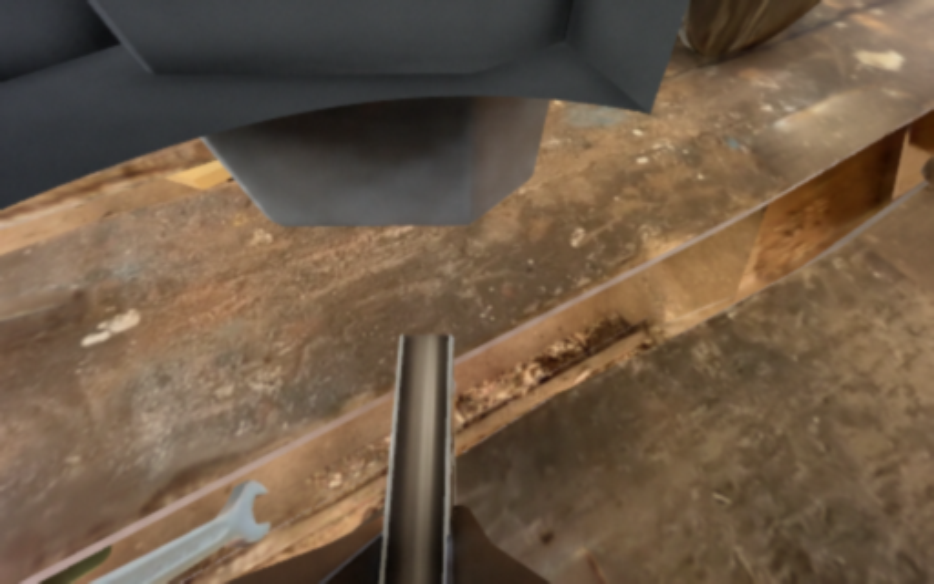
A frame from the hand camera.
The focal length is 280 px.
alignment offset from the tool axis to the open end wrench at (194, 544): left: 0.178 metres and down: 0.091 metres
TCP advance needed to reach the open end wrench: 0.125 metres
